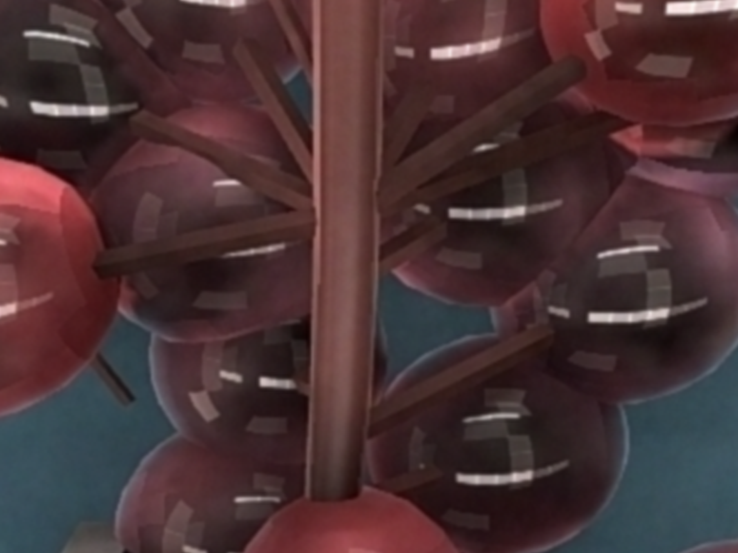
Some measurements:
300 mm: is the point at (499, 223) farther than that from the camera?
no

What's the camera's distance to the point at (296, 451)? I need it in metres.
approximately 0.105 m

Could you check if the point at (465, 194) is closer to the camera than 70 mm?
no

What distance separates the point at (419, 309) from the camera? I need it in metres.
approximately 0.164 m

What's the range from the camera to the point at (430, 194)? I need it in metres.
approximately 0.095 m

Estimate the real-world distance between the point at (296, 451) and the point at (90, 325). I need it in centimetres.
approximately 2.0 cm

